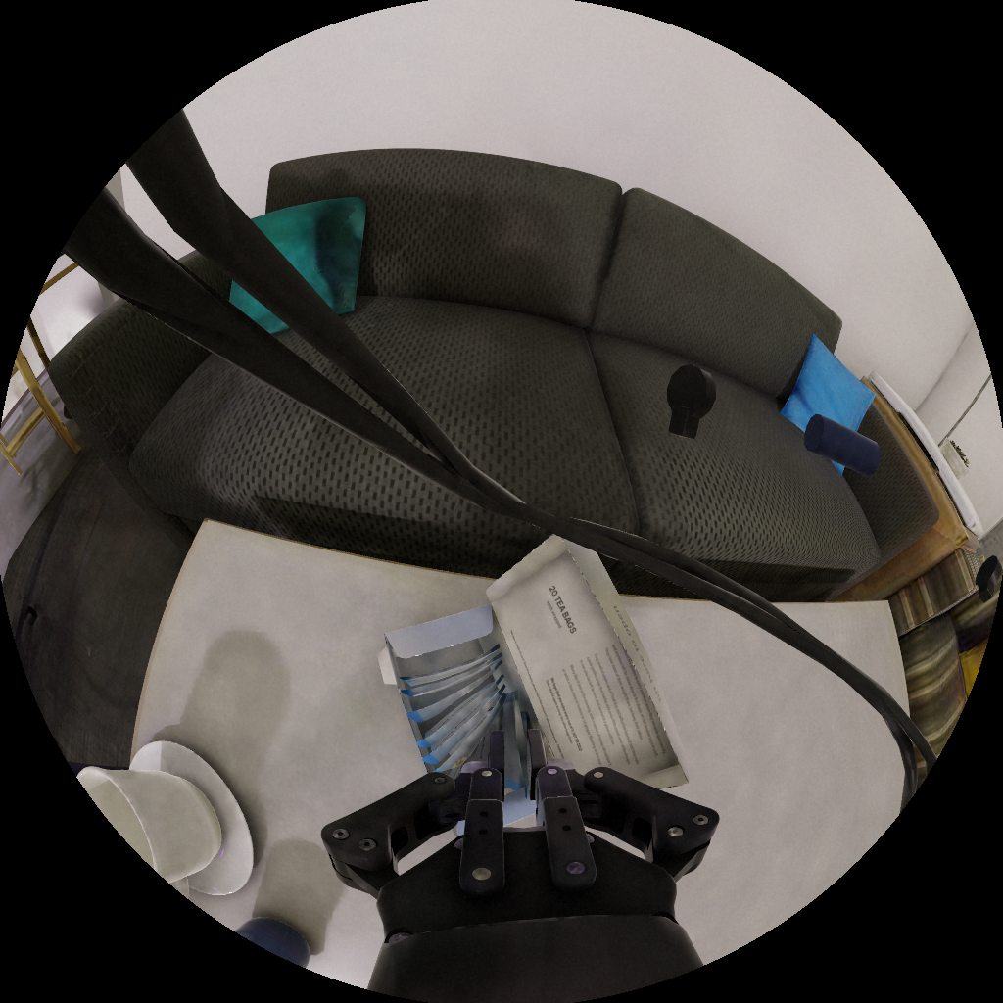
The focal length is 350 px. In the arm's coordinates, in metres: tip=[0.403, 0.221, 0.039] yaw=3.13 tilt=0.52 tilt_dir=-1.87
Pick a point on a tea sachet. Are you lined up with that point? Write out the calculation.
Tea sachet: at (459, 715)
Going straight down, the gripper lands at: (500, 740)
Offset right in the picture ≈ -0.029 m
Offset up in the picture ≈ 0.017 m
Picture right, in the arm's axes = (cos(yaw), sin(yaw)) = (cos(3.13), sin(3.13)) = (-1.000, 0.012)
Picture up, in the arm's axes = (-sin(yaw), cos(yaw)) = (-0.012, -1.000)
Move = offset right × picture right + offset up × picture up = -0.029 × (-1.000, 0.012) + 0.017 × (-0.012, -1.000) = (0.029, -0.017) m
Target = tip + move = (0.403, 0.221) + (0.029, -0.017) = (0.432, 0.204) m
Length of the move = √(0.029² + (-0.017)²) = 0.034 m
Lined up (within 0.02 m)? 0.034 ≥ 0.02, so no
